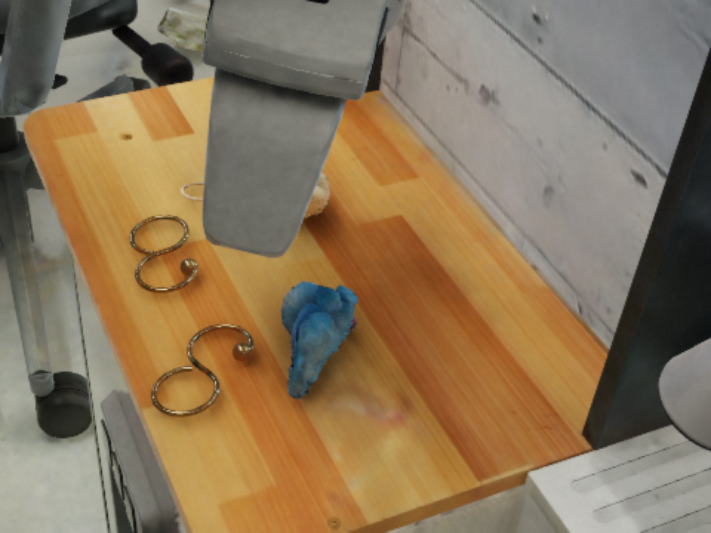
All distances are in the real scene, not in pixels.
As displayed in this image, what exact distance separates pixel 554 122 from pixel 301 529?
26.3 centimetres

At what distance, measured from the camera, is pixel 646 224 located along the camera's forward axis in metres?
0.558

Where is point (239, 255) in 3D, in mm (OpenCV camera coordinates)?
(-69, -7, 653)

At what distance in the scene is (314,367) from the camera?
55.7 cm

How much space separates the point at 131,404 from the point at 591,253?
0.925ft

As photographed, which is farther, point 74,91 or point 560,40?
point 74,91

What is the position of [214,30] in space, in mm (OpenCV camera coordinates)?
(-52, -87, 405)

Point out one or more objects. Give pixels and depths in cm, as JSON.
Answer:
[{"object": "blue plush toy", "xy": [310, 322], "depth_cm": 55.9}, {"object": "metal hook", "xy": [239, 350], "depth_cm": 58.0}, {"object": "curved metal wire", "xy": [187, 264], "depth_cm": 62.9}]

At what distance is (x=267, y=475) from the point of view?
0.531 m

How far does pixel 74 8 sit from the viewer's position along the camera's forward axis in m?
1.085

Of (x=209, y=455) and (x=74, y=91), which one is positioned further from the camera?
(x=74, y=91)

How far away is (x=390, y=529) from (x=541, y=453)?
87mm

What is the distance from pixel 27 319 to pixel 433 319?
2.512 feet

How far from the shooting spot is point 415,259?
66.1cm

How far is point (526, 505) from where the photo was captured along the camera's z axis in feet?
1.834

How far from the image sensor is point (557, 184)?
0.623 meters

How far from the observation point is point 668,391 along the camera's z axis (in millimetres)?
400
